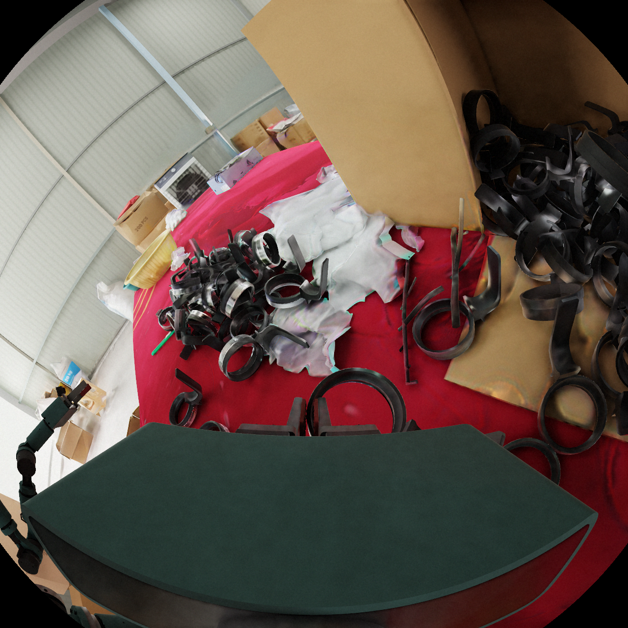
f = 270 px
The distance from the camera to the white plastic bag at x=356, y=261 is 39 cm.
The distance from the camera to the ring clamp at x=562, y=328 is 16 cm.
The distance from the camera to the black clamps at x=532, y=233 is 23 cm.
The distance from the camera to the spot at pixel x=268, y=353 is 41 cm.
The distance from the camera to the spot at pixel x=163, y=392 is 54 cm.
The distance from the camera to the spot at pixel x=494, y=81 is 32 cm.
